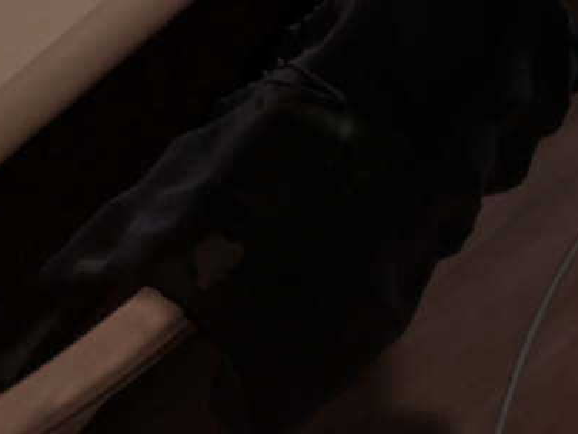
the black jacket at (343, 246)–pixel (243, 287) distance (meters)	0.06
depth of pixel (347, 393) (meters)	2.15
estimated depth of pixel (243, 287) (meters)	1.28
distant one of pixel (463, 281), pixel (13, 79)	pixel (463, 281)
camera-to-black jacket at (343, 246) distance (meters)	1.31
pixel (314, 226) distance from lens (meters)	1.28
